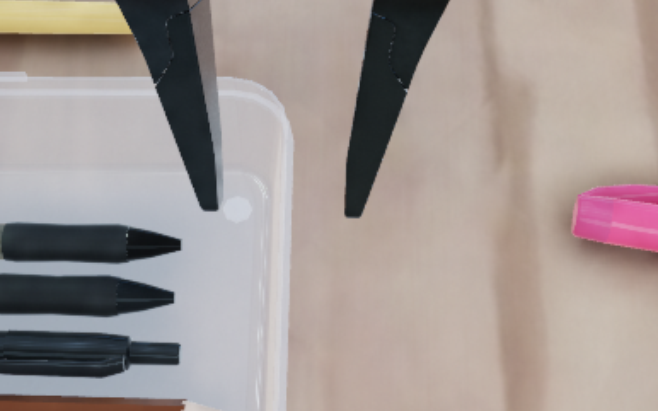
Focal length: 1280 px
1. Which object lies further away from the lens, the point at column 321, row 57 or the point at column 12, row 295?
point at column 321, row 57
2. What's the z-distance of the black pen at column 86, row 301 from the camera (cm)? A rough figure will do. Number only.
33
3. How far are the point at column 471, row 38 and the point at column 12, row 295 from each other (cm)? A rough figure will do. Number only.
16
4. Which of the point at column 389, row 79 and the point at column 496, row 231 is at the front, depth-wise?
point at column 389, row 79
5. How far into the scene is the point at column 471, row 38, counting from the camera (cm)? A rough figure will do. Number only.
39
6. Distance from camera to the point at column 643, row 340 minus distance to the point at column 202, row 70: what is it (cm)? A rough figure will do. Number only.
5
